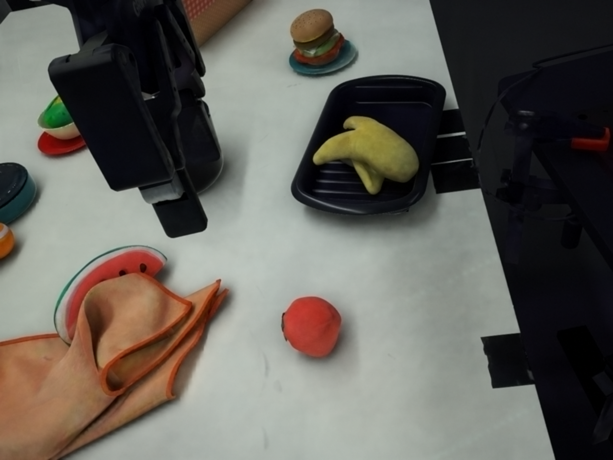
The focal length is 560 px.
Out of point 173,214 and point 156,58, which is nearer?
point 156,58

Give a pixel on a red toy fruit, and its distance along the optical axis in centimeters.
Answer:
[310,330], 49.1 centimeters

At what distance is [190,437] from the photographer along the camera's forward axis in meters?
0.496

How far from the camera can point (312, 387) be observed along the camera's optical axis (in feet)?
1.658

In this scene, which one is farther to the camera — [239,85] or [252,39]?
[252,39]

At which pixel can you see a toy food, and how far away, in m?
(342, 39), 0.853 m

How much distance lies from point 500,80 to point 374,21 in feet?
0.928

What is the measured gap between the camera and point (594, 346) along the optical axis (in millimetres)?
1219

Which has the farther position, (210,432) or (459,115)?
(459,115)

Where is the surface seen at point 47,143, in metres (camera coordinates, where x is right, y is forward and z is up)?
(-0.398, 0.865, 0.132)

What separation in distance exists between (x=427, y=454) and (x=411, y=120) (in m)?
0.429

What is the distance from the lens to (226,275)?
2.025 feet

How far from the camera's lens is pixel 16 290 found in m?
0.667

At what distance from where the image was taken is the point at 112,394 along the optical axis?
0.518 m

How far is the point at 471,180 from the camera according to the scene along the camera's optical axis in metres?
0.640

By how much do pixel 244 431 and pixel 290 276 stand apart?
17.0cm

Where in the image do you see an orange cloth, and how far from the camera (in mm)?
(111, 388), 530 mm

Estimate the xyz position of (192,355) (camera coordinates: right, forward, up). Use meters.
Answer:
(-0.112, 0.554, -0.124)

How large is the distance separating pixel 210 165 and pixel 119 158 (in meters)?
0.475

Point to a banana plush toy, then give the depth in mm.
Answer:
[375,154], 615 mm

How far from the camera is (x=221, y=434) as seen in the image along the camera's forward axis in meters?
0.492
